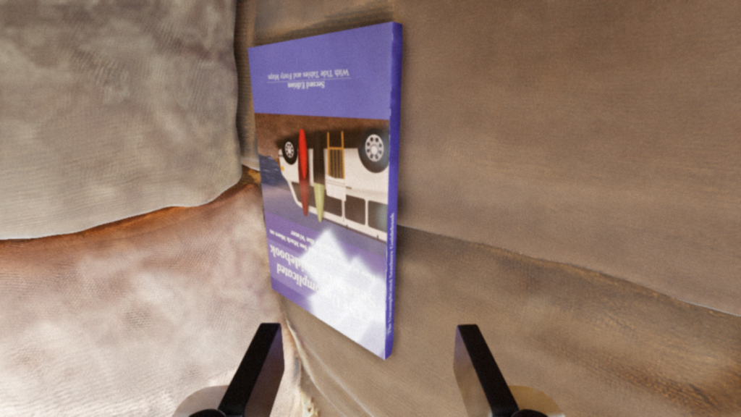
Depth-wise, along the approach, the purple book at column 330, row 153 lies in front of the fingers by 13.1 cm.
With respect to the gripper tips, the lateral displacement of the purple book is 2.8 cm to the left.
The forward offset of pixel column 90, row 62 from the gripper's fingertips along the gripper's axis is 11.8 cm.
The straight-line distance between the gripper tips and pixel column 143, row 127 is 23.1 cm.
